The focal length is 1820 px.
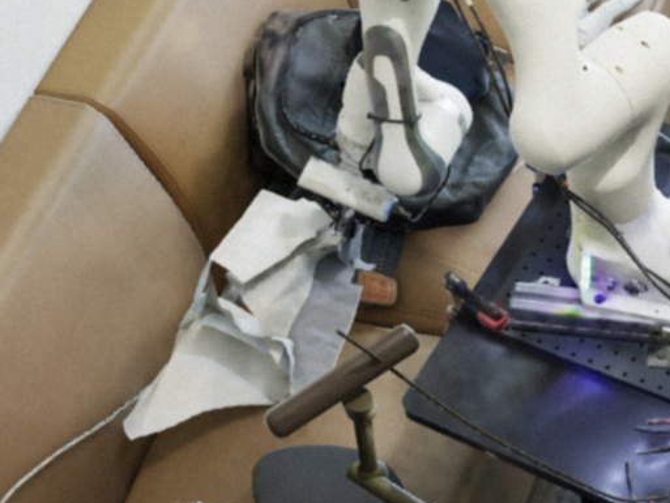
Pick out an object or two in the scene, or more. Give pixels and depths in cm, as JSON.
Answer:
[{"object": "white cloth", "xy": [216, 354], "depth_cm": 278.2}]

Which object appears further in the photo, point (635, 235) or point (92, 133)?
point (92, 133)

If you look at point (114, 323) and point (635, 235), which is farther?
point (114, 323)

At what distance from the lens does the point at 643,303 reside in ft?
7.875

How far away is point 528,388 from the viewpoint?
2.436 metres

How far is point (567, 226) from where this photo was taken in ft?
8.434

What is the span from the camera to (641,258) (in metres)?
2.347

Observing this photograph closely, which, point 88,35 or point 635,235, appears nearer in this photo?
point 635,235

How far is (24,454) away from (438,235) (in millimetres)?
771

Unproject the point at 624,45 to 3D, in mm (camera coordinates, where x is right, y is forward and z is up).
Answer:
(346, 2171, 246)

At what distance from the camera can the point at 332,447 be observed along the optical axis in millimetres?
2652

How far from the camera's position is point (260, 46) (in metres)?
2.951

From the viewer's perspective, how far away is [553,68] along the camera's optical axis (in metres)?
2.136

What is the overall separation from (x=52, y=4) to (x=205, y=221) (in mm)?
422

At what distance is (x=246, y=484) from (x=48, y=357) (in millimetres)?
363

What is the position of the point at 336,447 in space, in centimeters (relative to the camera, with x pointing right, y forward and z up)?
(0.2, 265.1, -28.5)

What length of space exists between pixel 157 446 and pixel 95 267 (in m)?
0.332

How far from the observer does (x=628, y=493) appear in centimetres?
231.3
